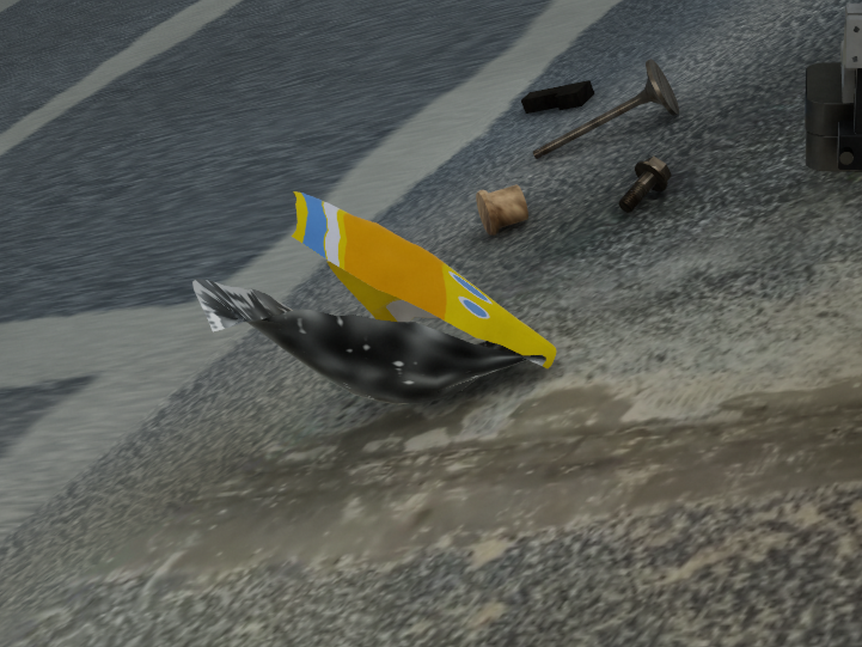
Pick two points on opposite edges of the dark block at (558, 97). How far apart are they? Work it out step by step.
Physical size ≈ 4.6 cm
Endpoints: (522, 105), (594, 91)
Apparent size = √((594 - 522)² + (105 - 91)²) = 73 px
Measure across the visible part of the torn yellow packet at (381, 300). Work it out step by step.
Physical size ≈ 6.8 cm
Endpoints: (342, 388), (409, 241)
Apparent size = √((409 - 342)² + (388 - 241)²) = 162 px
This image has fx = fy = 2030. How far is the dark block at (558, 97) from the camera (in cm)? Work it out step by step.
Distance = focal length × physical size / apparent size = 2030 × 4.6 / 73 = 127.9 cm
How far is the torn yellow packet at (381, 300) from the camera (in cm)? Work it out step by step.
Distance = focal length × physical size / apparent size = 2030 × 6.8 / 162 = 85.2 cm
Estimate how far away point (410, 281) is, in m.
0.844
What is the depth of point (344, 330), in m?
0.826
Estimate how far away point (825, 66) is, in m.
0.663
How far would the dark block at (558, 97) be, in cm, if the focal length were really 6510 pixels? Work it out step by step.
Distance = focal length × physical size / apparent size = 6510 × 4.6 / 73 = 410.2 cm
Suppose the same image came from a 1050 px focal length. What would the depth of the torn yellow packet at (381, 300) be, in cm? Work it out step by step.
Distance = focal length × physical size / apparent size = 1050 × 6.8 / 162 = 44.1 cm
